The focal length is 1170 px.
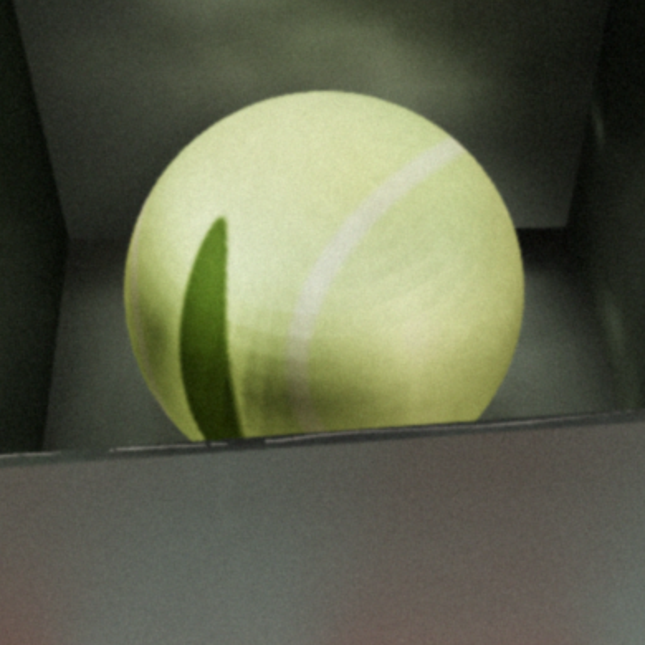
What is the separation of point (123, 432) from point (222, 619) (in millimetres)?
74

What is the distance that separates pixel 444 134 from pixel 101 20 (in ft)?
0.210

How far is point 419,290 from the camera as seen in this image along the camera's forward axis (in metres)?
0.156

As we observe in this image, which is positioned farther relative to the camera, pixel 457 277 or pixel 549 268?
pixel 549 268

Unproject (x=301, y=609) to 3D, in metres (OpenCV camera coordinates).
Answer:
(-0.002, 0.033, 0.133)

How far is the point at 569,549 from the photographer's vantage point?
0.410 ft

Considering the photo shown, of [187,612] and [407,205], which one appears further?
[407,205]

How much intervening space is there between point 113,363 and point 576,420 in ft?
0.402

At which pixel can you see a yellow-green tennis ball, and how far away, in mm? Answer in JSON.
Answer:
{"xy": [353, 270], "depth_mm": 154}

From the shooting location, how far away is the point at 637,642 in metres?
0.147

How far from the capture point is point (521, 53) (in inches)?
7.93

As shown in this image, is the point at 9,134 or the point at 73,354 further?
the point at 73,354

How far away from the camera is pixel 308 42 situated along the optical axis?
0.199 metres

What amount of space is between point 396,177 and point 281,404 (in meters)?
0.034

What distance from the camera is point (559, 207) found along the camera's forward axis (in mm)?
227

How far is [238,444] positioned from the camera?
0.345 ft

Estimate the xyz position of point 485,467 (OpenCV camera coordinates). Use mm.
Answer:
(15, 13, 110)

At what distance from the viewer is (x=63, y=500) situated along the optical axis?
0.110 metres
